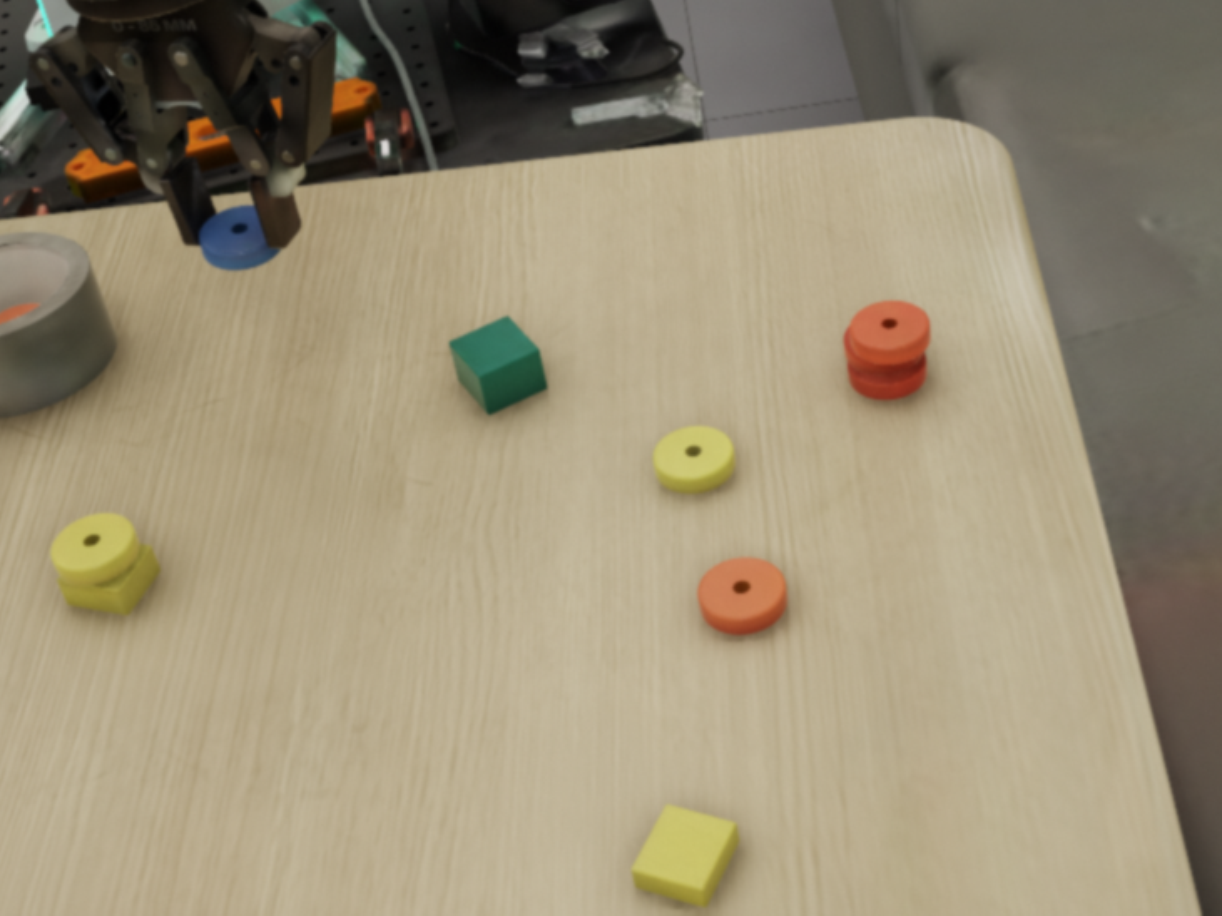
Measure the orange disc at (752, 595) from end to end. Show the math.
Actual span ≈ 3.7 cm
Edges: (697, 595), (787, 595)
Span in the image = 787 - 697 = 90 px
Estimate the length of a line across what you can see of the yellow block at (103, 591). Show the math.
Actual span ≈ 4.1 cm
Edges: (71, 605), (160, 568)
Span in the image = √((160 - 71)² + (605 - 568)²) = 96 px
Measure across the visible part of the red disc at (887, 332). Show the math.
Actual span ≈ 3.7 cm
Edges: (849, 332), (931, 332)
Span in the image = 931 - 849 = 82 px
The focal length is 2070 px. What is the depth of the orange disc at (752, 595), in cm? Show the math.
Distance from the camera = focal length × actual span / span in the image = 2070 × 3.7 / 90 = 85.1 cm
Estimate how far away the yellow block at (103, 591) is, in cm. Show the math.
Distance from the camera = focal length × actual span / span in the image = 2070 × 4.1 / 96 = 88.4 cm
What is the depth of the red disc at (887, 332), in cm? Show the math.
Distance from the camera = focal length × actual span / span in the image = 2070 × 3.7 / 82 = 93.4 cm
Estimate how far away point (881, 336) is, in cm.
93.8
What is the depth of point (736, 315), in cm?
101.6
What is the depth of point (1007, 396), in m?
0.94
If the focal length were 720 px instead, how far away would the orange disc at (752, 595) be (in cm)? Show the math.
Distance from the camera = focal length × actual span / span in the image = 720 × 3.7 / 90 = 29.6 cm
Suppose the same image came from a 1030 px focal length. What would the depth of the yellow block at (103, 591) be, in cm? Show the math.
Distance from the camera = focal length × actual span / span in the image = 1030 × 4.1 / 96 = 44.0 cm
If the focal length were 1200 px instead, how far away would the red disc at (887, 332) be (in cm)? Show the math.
Distance from the camera = focal length × actual span / span in the image = 1200 × 3.7 / 82 = 54.1 cm
